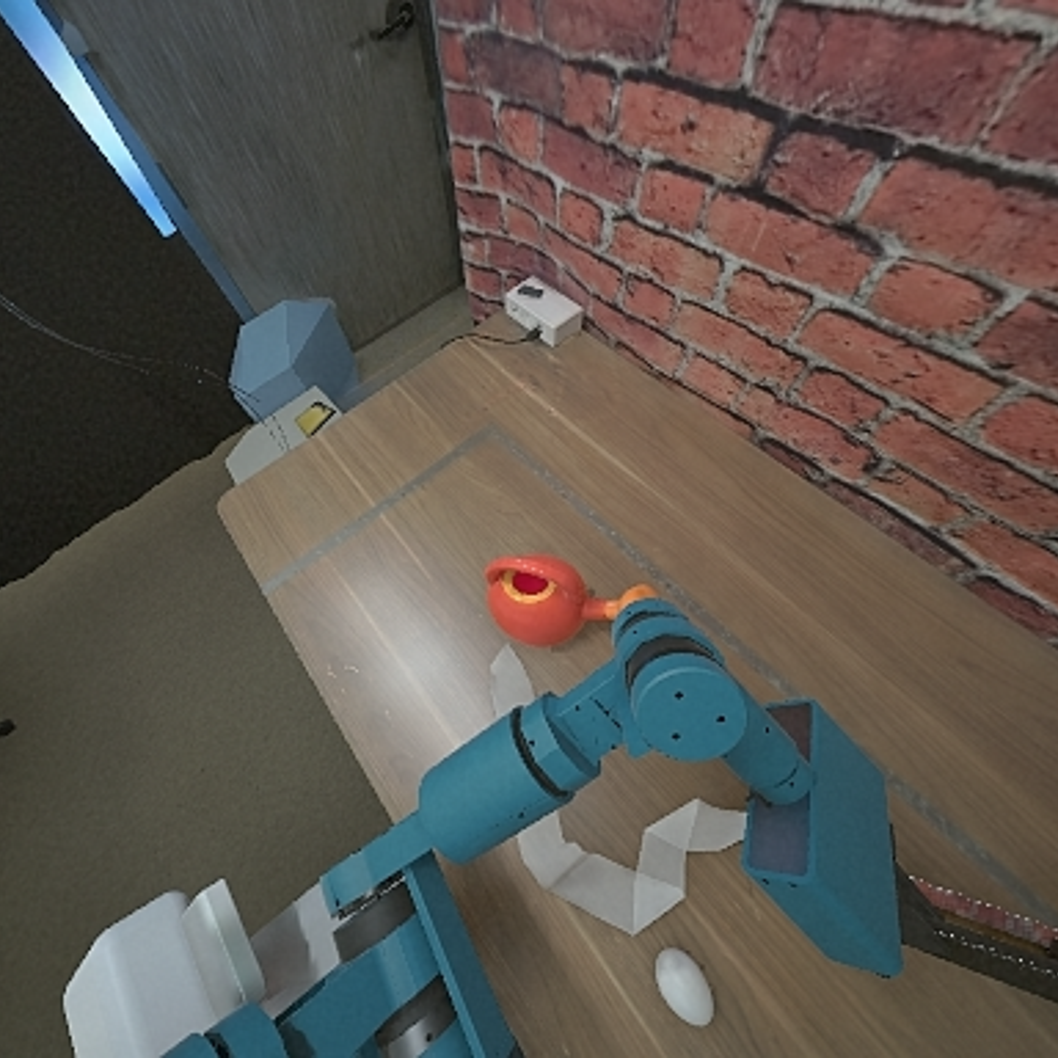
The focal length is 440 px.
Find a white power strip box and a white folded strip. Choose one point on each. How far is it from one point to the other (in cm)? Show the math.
White power strip box: pixel (533, 296), depth ≈ 82.6 cm
White folded strip: pixel (632, 894), depth ≈ 47.1 cm
Gap across the image ≈ 83.1 cm
Depth gap = 82.6 - 47.1 = 35.5 cm
Straight-line distance = √(gap across the image² + depth gap²) = √(83.1² + 35.5²) = 90.4 cm
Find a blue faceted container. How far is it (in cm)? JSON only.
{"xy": [298, 365], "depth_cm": 174.8}
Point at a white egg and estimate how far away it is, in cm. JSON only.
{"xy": [676, 968], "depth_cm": 41.6}
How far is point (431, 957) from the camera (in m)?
0.307
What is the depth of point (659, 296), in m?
0.644
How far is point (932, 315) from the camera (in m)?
0.420
